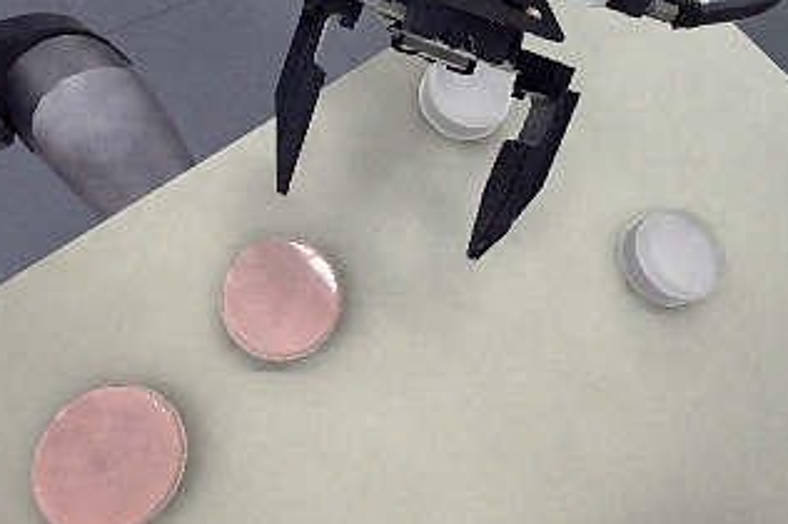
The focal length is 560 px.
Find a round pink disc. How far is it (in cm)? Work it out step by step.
Pixel: (96, 482)
Endpoints: (58, 411), (157, 511)
Size in pixels = sqrt((157 - 58)^2 + (511 - 411)^2) = 141 px
True size: about 5.4 cm
Distance from the camera = focal length * true size / size in pixels = 560 * 5.4 / 141 = 21.4 cm
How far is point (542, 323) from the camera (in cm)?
28.9
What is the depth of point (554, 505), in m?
0.257
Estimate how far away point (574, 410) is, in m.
0.275
